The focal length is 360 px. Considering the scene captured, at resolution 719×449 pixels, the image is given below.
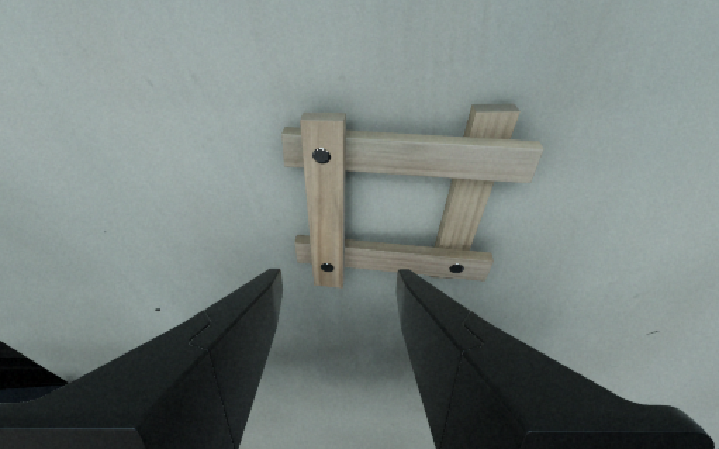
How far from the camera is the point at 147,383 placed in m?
0.06

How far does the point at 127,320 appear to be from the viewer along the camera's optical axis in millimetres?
270

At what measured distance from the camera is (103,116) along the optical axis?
6.00 inches

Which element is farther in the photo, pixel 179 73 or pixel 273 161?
pixel 273 161

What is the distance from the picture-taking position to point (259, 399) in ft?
1.23

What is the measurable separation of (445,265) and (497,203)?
0.04 m

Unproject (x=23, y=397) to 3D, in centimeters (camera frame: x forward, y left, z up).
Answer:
(32.7, 31.2, -16.0)

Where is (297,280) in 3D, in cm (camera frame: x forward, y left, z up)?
(23.6, 4.1, -3.6)

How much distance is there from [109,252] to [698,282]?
0.37 meters

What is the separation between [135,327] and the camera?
277 millimetres

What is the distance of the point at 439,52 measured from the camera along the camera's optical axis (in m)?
0.14

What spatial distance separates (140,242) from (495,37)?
0.21m

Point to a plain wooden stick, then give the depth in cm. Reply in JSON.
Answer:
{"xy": [459, 159], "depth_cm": 15.4}

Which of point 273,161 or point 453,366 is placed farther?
point 273,161

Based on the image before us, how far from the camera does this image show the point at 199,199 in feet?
0.61

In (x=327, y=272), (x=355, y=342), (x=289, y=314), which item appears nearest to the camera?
(x=327, y=272)

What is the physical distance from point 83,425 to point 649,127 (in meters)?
0.21

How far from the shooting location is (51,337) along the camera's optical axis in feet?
0.94
